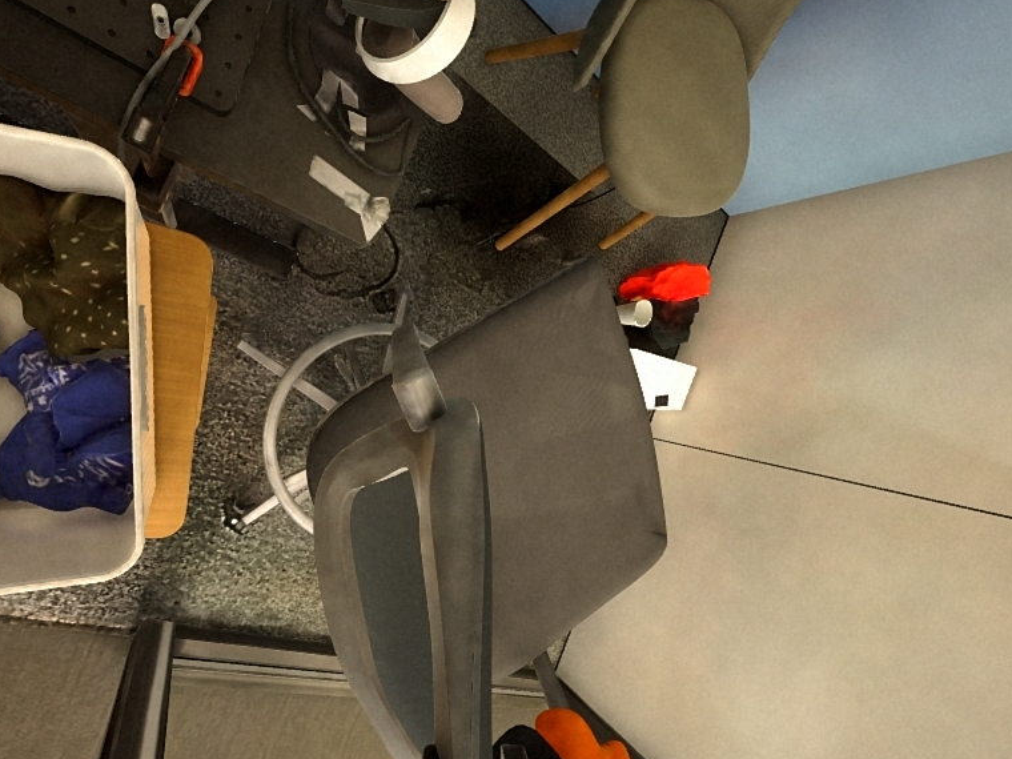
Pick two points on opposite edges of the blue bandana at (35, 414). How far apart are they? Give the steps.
True span ≈ 14.3 cm
Edge pixels: (29, 503), (42, 334)
Span in the image = √((42 − 29)² + (503 − 334)²) = 169 px
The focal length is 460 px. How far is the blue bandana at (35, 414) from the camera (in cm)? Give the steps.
Distance = focal length × true span / span in the image = 460 × 14.3 / 169 = 38.9 cm
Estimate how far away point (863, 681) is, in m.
1.074
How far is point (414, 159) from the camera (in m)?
1.238
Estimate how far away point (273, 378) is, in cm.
115.3
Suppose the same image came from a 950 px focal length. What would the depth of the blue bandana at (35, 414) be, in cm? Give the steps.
Distance = focal length × true span / span in the image = 950 × 14.3 / 169 = 80.4 cm
